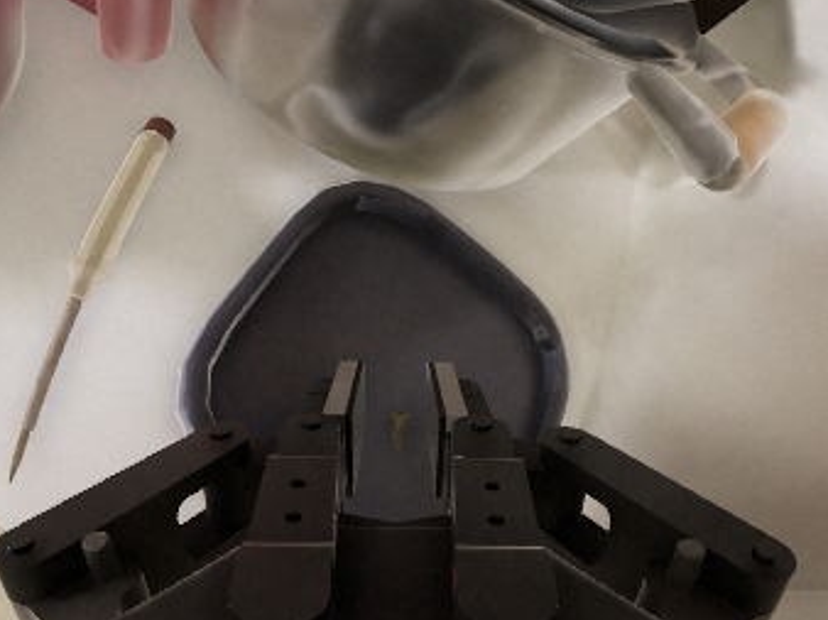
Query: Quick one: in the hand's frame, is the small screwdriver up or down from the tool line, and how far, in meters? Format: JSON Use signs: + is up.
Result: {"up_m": 0.038}
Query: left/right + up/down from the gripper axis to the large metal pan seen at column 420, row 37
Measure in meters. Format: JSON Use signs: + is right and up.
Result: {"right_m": 0.007, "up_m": 0.104}
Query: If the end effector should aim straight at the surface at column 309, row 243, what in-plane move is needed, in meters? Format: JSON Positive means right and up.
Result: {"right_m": -0.032, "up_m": 0.035}
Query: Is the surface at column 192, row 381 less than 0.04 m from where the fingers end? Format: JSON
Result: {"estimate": false}
